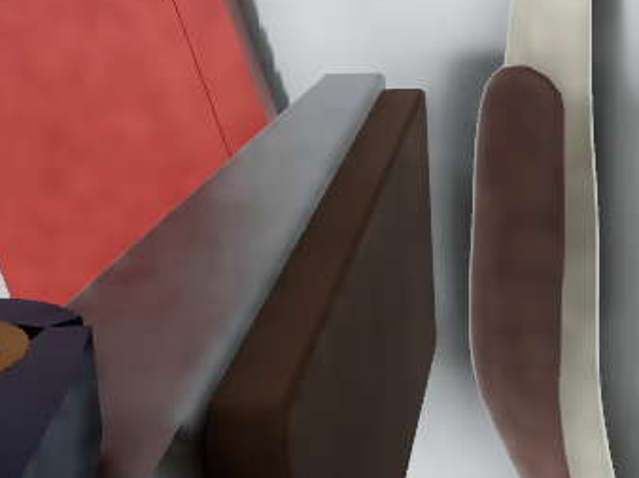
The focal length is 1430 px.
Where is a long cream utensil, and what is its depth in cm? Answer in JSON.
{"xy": [558, 392], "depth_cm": 11.9}
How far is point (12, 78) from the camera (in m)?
0.121
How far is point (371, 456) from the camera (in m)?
0.074
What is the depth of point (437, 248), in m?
0.129
